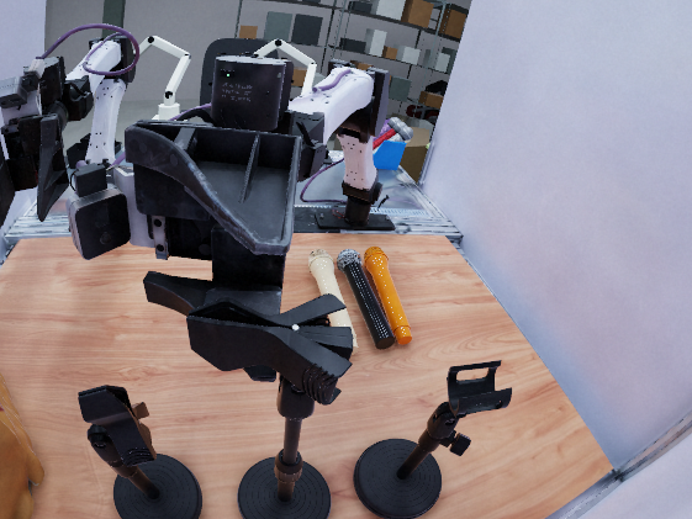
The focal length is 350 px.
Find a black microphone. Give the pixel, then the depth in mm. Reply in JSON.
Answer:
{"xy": [352, 261], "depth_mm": 678}

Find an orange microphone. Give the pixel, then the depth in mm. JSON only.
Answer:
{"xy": [375, 254], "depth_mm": 706}

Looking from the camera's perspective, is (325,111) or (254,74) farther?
(325,111)

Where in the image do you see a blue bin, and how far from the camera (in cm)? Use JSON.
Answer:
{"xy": [383, 159], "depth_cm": 121.3}

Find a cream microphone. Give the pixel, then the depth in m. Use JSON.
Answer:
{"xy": [327, 277], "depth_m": 0.630}

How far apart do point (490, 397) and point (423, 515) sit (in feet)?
0.779

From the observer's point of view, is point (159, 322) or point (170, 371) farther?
point (159, 322)

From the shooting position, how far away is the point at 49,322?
1.476 ft

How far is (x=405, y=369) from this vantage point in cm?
54.2

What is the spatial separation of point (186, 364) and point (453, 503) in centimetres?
42.0

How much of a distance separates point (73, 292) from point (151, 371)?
0.254 m

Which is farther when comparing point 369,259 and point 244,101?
point 369,259

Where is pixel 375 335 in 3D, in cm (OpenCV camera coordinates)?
(4.7, 12.3, 55.6)

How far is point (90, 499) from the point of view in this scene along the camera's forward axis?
0.888ft

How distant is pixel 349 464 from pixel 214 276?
314mm

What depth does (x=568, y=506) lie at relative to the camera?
36.9 cm

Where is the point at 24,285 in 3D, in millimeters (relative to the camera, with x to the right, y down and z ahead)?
(-639, 48, 489)

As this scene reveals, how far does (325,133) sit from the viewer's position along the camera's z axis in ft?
1.221

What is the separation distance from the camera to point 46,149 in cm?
30.3

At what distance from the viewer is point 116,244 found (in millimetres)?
216

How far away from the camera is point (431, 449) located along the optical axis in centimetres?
30.5
